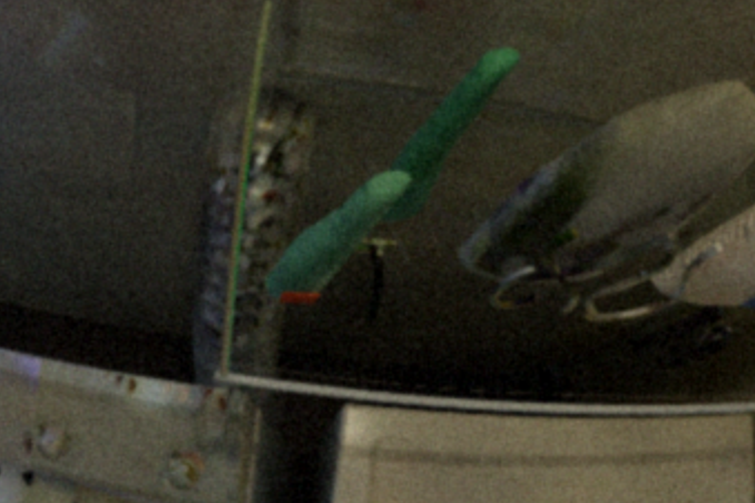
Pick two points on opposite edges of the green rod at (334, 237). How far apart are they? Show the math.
True size ~ 2.9 cm
Endpoints: (316, 223), (351, 251)
Size in the image = sqrt((351 - 316)**2 + (251 - 223)**2) = 45 px
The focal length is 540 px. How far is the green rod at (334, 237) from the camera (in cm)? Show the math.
Distance = focal length * true size / size in the image = 540 * 2.9 / 45 = 34.8 cm
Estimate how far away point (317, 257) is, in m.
0.340
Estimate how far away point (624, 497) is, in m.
0.624
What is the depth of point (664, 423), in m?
0.670
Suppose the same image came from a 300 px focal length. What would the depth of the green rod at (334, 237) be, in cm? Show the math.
Distance = focal length * true size / size in the image = 300 * 2.9 / 45 = 19.3 cm
